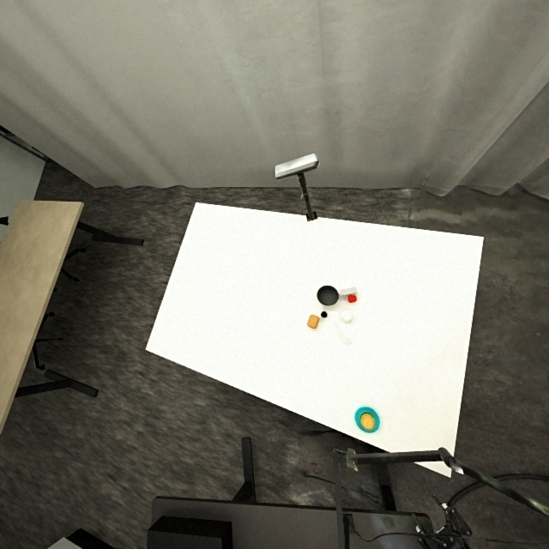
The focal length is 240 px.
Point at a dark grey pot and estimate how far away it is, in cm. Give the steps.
Location: (324, 294)
Endpoints: (320, 302), (335, 288)
Size in the image = √((335 − 320)² + (302 − 288)²) = 21 px
Physical size ≈ 10.1 cm
Distance = focal length × physical size / size in the image = 240 × 10.1 / 21 = 115.4 cm
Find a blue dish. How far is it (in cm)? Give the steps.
Location: (359, 425)
Endpoints: (359, 427), (375, 411)
Size in the image = √((375 − 359)² + (427 − 411)²) = 23 px
Physical size ≈ 9.5 cm
Distance = focal length × physical size / size in the image = 240 × 9.5 / 23 = 99.1 cm
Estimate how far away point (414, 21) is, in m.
0.916
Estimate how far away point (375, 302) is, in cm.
105.6
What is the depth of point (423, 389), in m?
0.932
